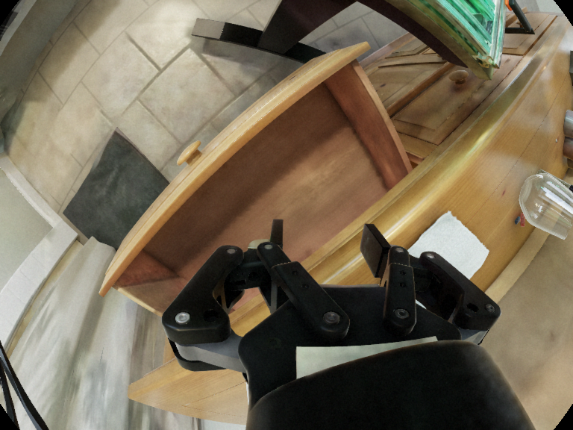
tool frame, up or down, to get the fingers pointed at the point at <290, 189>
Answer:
down
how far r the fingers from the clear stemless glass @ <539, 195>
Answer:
355 mm
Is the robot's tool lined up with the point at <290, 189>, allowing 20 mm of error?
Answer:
no
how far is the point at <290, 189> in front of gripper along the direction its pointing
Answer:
270 mm
